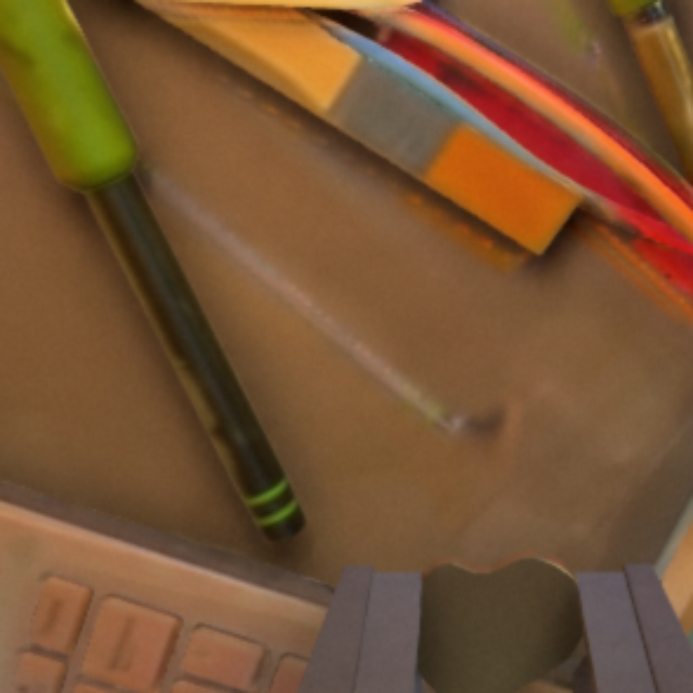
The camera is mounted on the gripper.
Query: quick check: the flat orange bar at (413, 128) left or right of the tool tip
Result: Left
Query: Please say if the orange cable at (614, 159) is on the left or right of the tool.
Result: Right
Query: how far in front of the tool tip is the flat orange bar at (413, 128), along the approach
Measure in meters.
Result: 0.030 meters
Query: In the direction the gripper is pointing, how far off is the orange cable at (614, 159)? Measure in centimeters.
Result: 2.1 centimeters
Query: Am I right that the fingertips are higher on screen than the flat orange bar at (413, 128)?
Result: No
